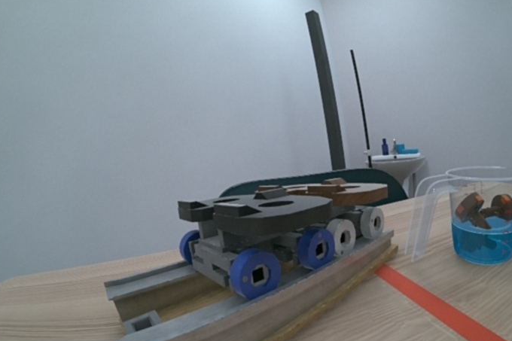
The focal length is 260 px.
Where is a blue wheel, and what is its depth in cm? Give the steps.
Position in the image: (248, 269)
Opposite edges: (231, 283), (278, 261)
Size in the image = sqrt((278 - 231)**2 + (283 - 261)**2) = 52 px
True size ~ 3.3 cm
Depth = focal length * true size / size in the image = 260 * 3.3 / 52 = 16.5 cm
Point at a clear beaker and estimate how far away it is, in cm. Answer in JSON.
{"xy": [496, 195], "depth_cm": 16.7}
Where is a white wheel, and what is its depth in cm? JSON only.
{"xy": [375, 227], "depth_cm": 25.4}
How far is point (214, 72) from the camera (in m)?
1.267
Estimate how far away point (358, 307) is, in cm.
18.7
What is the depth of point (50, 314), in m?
0.206
